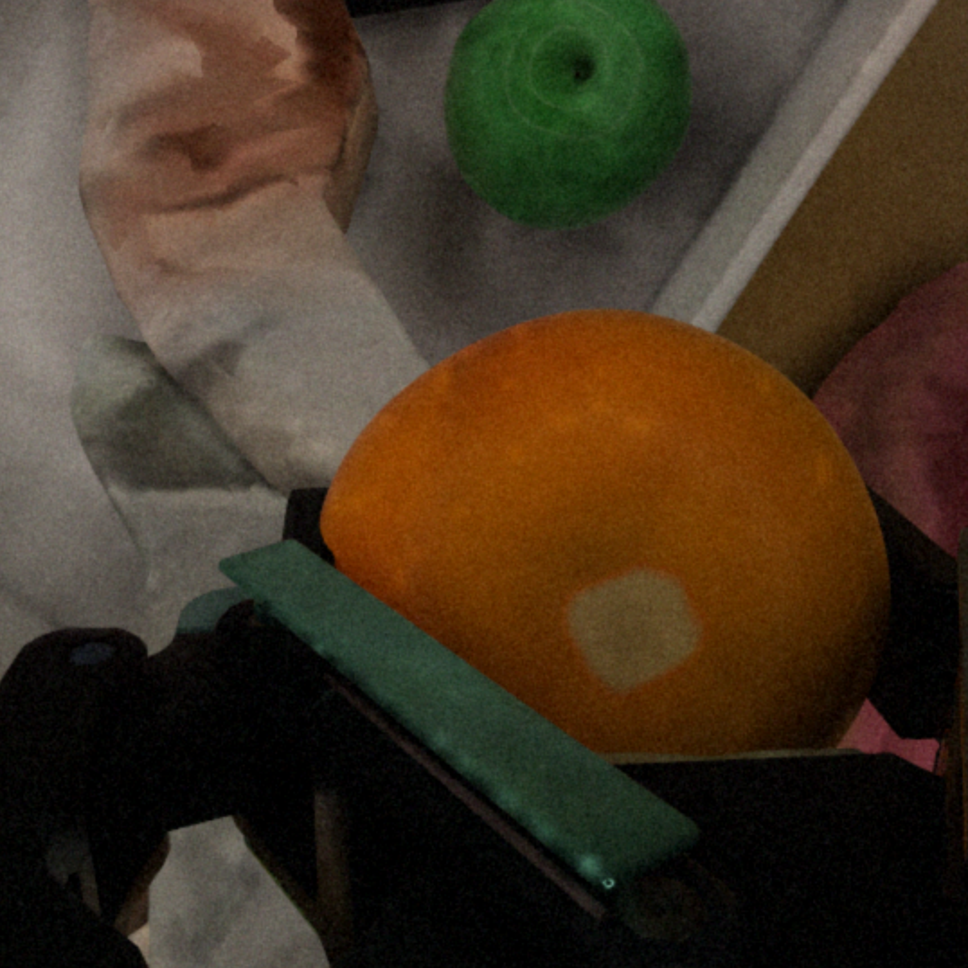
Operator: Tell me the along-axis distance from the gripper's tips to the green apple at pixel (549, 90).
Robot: 17.9cm
